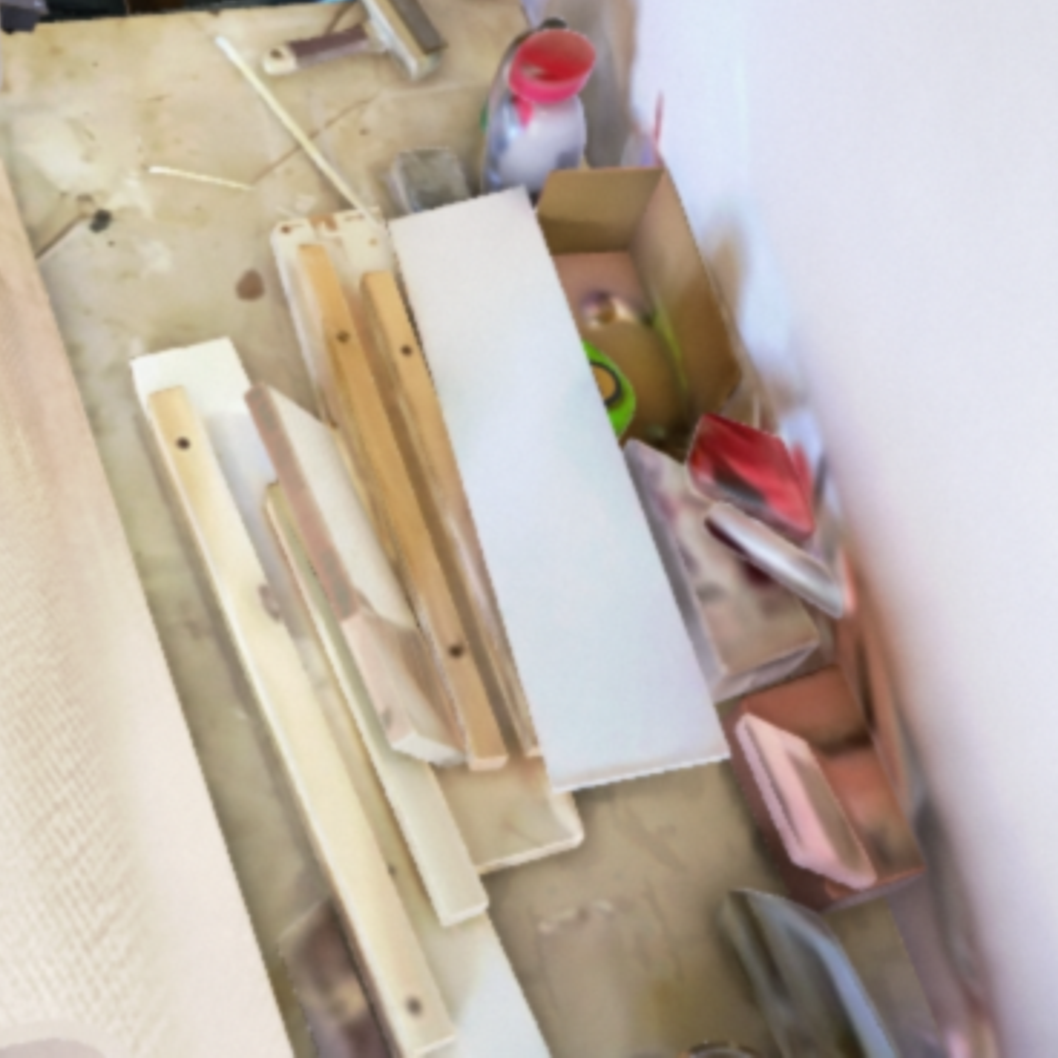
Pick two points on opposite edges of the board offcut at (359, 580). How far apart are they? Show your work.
Physical size ≈ 23.7 cm
Endpoints: (280, 393), (437, 764)
Apparent size = √((437 - 280)² + (764 - 393)²) = 403 px
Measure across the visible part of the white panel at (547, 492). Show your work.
Physical size ≈ 9.5 cm
Endpoints: (472, 515), (626, 469)
Apparent size = √((626 - 472)² + (515 - 469)²) = 161 px
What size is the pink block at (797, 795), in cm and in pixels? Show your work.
Physical size ≈ 9.4 cm
Endpoints: (759, 718), (840, 882)
Apparent size = √((840 - 759)² + (882 - 718)²) = 183 px
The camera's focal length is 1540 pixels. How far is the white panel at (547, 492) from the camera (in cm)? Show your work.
Distance = focal length × physical size / apparent size = 1540 × 9.5 / 161 = 90.9 cm
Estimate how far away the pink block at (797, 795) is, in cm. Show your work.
Distance = focal length × physical size / apparent size = 1540 × 9.4 / 183 = 79.1 cm
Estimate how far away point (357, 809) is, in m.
0.820
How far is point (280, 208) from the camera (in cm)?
106.2
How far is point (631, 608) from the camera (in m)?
0.856
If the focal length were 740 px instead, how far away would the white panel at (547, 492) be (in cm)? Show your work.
Distance = focal length × physical size / apparent size = 740 × 9.5 / 161 = 43.7 cm
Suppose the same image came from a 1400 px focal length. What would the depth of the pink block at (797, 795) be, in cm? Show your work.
Distance = focal length × physical size / apparent size = 1400 × 9.4 / 183 = 71.9 cm
